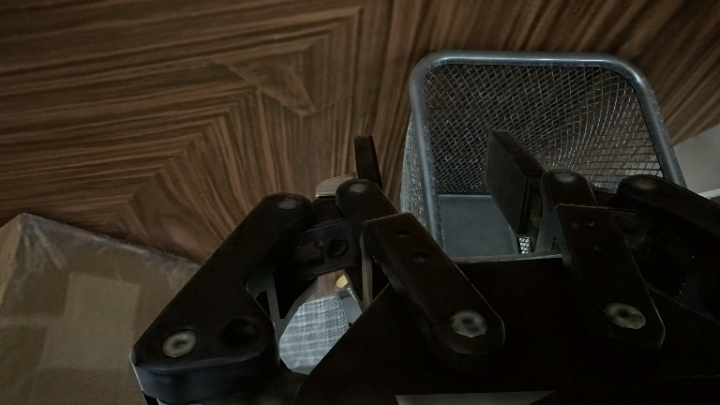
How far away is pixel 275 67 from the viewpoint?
0.185 metres

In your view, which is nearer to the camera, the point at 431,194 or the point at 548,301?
the point at 548,301

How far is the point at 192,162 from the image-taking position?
23.6 cm

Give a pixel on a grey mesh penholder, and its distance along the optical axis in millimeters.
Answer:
[457, 221], 273 millimeters

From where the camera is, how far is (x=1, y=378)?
229 millimetres

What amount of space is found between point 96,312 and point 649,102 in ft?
0.983

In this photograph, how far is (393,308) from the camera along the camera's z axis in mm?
88

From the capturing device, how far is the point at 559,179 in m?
0.125

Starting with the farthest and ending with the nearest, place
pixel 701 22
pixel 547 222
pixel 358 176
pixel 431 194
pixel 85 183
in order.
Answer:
pixel 85 183 → pixel 701 22 → pixel 431 194 → pixel 358 176 → pixel 547 222

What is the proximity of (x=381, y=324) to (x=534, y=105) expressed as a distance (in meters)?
0.164

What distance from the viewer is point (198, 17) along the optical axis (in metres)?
0.162

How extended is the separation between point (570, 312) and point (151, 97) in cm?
17.7

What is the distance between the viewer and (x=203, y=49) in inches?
6.85

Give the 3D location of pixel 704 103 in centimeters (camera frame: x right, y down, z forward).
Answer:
(16.7, -4.8, 22.8)

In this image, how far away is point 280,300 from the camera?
12.1 cm

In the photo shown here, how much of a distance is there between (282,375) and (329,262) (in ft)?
0.147

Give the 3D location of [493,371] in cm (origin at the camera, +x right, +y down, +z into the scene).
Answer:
(2.1, 2.7, 7.4)

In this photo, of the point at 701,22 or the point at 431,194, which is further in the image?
the point at 701,22
